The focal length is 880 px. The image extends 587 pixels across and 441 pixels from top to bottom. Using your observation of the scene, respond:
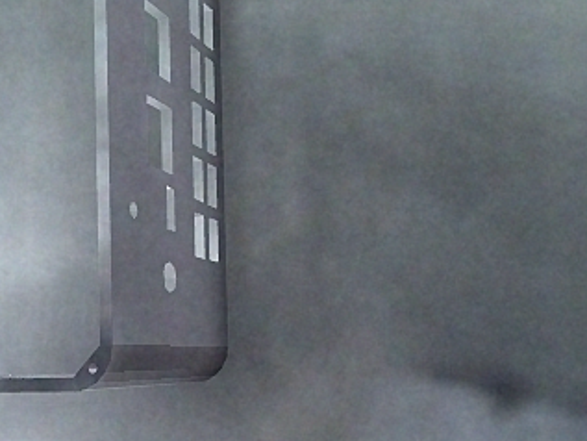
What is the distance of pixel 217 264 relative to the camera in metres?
0.205

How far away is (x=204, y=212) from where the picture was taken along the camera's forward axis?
0.200m

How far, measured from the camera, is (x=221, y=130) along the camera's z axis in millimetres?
214

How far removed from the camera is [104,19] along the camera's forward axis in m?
0.163

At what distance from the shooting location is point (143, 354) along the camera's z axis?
6.52 inches

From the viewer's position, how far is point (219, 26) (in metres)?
0.219

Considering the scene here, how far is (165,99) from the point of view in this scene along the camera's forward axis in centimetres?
18.5

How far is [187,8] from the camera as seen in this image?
201 millimetres
